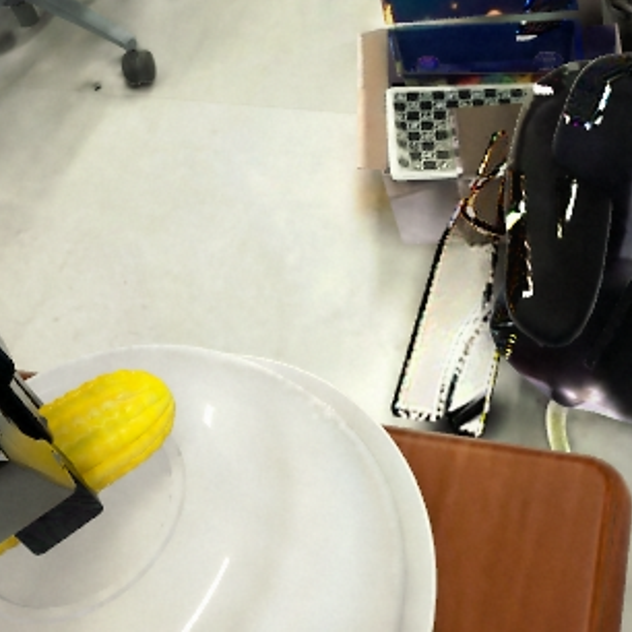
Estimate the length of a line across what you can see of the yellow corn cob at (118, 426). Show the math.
Physical span ~ 2.8 cm
Edges: (88, 380), (142, 462)
Span in the image = sqrt((142 - 88)**2 + (462 - 380)**2) = 98 px
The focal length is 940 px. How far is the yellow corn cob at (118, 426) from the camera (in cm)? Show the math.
Distance from the camera = focal length * physical span / span in the image = 940 * 2.8 / 98 = 26.9 cm
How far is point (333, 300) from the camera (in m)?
1.425
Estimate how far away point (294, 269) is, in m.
1.478
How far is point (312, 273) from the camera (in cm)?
146.6
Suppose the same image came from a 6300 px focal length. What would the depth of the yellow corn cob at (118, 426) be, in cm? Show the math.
Distance from the camera = focal length * physical span / span in the image = 6300 * 2.8 / 98 = 180.0 cm
